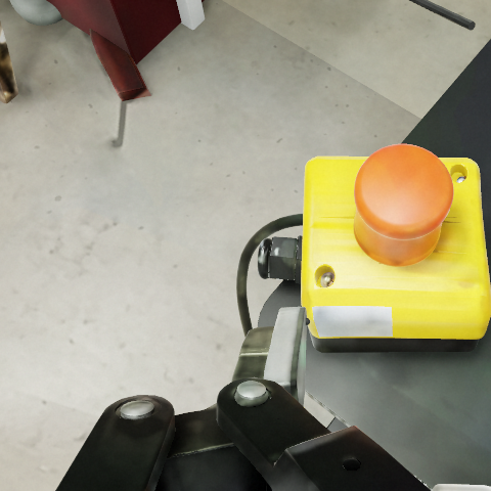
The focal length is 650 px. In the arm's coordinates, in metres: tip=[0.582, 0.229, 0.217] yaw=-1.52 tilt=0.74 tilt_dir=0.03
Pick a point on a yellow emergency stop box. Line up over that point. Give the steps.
Yellow emergency stop box: pixel (399, 280)
Where the gripper would land: (385, 418)
Error right in the picture ≈ -0.001 m
Error up in the picture ≈ 0.044 m
Picture right, in the arm's axes = (cos(yaw), sin(yaw)) = (cos(-1.52), sin(-1.52)) = (0.051, -0.999)
Picture up, in the arm's axes = (-sin(yaw), cos(yaw)) = (0.999, 0.051)
Move = error right × picture right + error up × picture up = -0.001 × (0.051, -0.999) + 0.044 × (0.999, 0.051) = (0.044, 0.003) m
New position = tip + move = (0.582, 0.229) + (0.044, 0.003) = (0.626, 0.232) m
Distance to move = √(0.044² + 0.003²) = 0.044 m
Lined up to begin with (within 0.02 m)? 0.044 ≥ 0.02, so no
